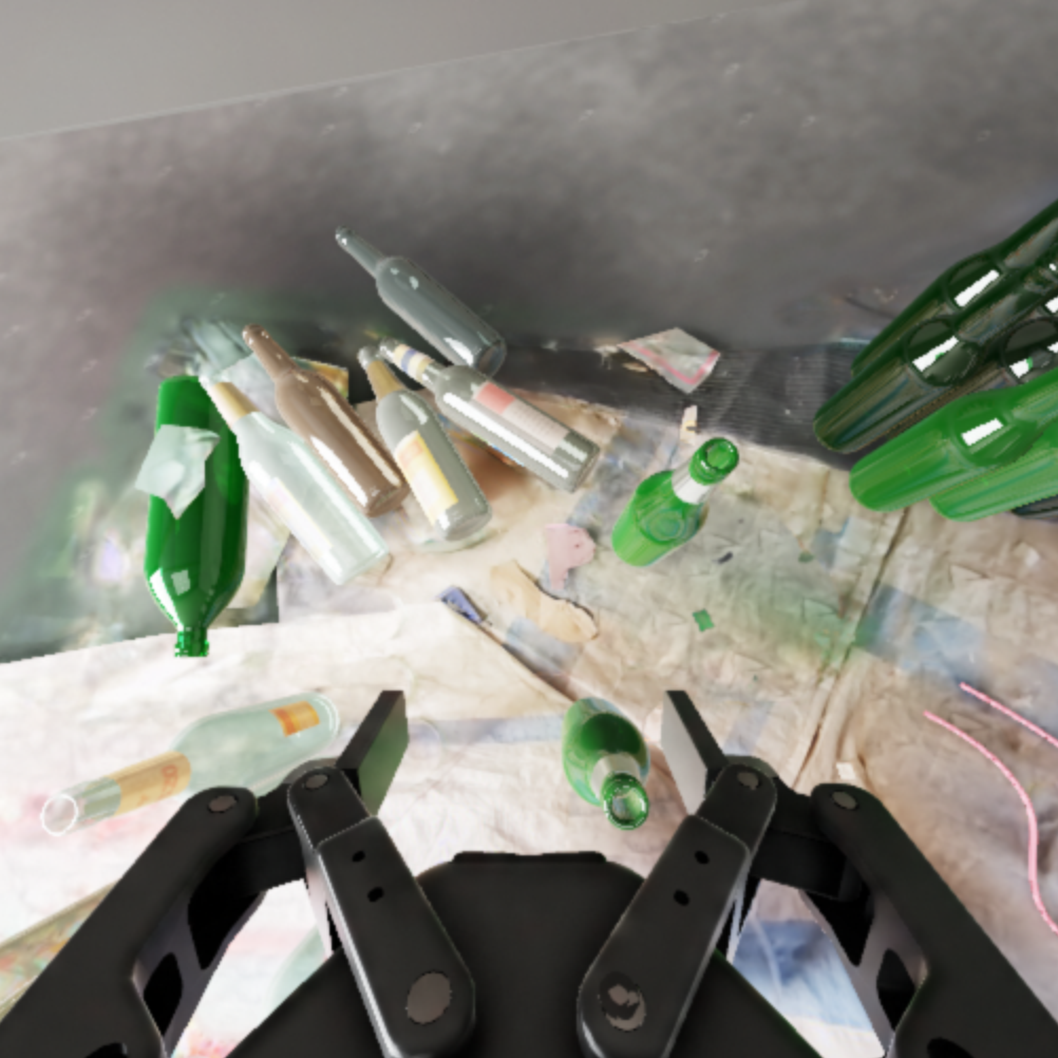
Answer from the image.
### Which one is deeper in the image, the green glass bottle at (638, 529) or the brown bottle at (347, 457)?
the brown bottle

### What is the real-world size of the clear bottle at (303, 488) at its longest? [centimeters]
26.7 cm

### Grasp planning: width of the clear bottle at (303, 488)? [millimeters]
70 mm

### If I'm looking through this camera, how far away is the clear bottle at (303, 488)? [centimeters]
46.2 cm

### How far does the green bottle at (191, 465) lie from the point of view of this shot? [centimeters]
44.1 cm

